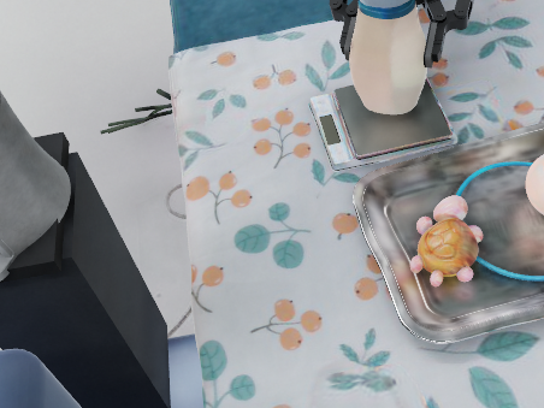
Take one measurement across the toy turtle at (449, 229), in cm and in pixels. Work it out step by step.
Real size ≈ 8.1 cm
Opposite edges: (441, 283), (455, 195)
Size in the image = √((455 − 441)² + (283 − 195)²) = 89 px
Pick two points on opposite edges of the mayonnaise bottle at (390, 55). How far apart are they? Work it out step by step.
Real size ≈ 6.8 cm
Opposite edges: (349, 57), (423, 54)
Size in the image = √((423 − 349)² + (57 − 54)²) = 74 px
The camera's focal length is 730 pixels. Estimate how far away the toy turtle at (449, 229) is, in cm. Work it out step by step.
Depth = focal length × real size / size in the image = 730 × 8.1 / 89 = 66.4 cm
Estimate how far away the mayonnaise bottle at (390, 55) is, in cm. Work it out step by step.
Depth = focal length × real size / size in the image = 730 × 6.8 / 74 = 67.1 cm
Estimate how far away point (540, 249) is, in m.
0.64
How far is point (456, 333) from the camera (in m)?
0.59
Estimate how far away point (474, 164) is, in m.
0.70
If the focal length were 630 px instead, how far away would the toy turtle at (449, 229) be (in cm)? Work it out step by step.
Depth = focal length × real size / size in the image = 630 × 8.1 / 89 = 57.3 cm
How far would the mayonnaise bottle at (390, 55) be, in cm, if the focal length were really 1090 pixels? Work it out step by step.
Depth = focal length × real size / size in the image = 1090 × 6.8 / 74 = 100.2 cm
